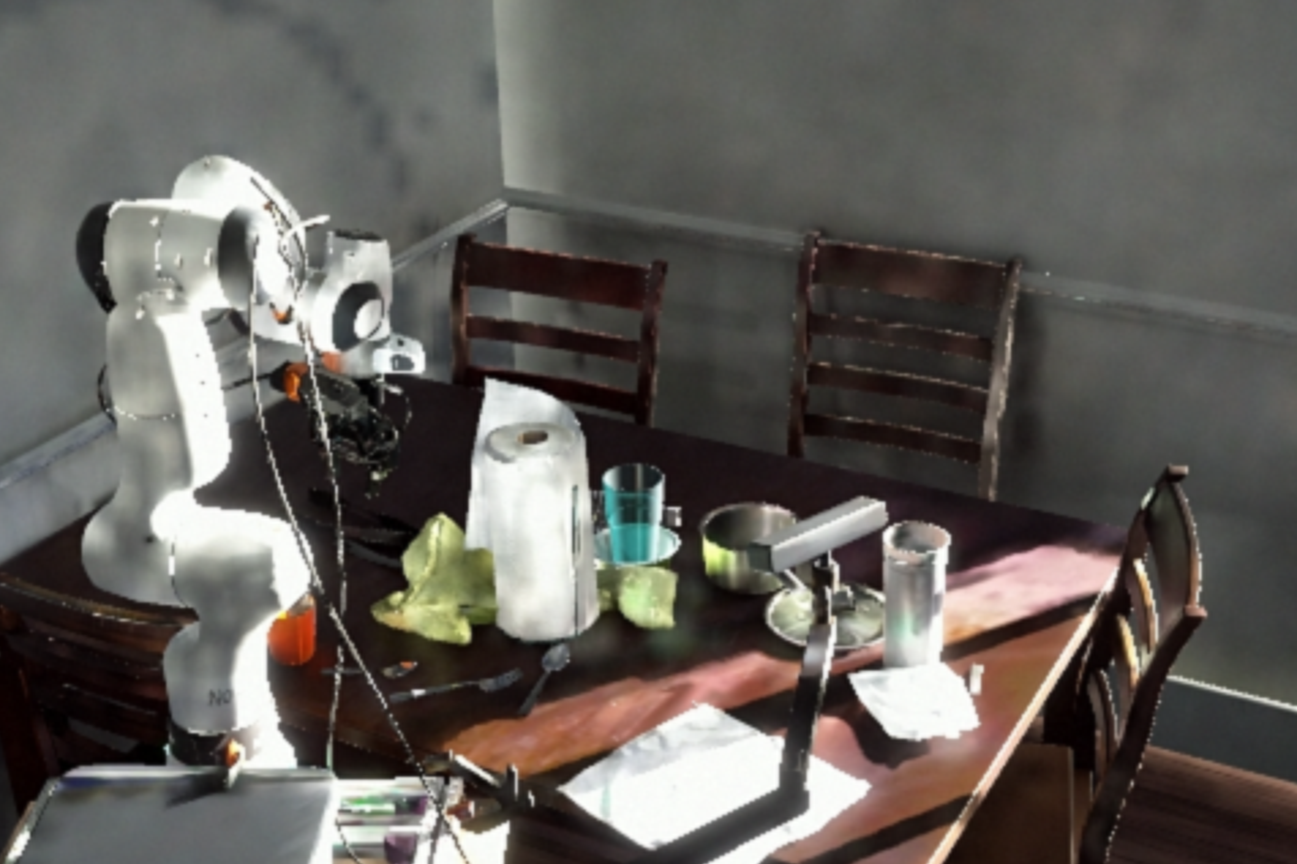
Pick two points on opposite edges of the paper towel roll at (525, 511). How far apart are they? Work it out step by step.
Real span ≈ 37.3 cm
Opposite edges: (517, 384), (535, 640)
Span in pixels = sqrt((535 - 517)^2 + (640 - 384)^2) = 257 px
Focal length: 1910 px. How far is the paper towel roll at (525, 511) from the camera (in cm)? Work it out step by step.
Distance from the camera = focal length * real span / span in pixels = 1910 * 37.3 / 257 = 277.2 cm
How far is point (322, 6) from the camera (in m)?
3.288
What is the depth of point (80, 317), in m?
2.944
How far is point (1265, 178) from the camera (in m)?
3.183
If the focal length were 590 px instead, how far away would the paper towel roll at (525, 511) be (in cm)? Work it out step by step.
Distance from the camera = focal length * real span / span in pixels = 590 * 37.3 / 257 = 85.6 cm
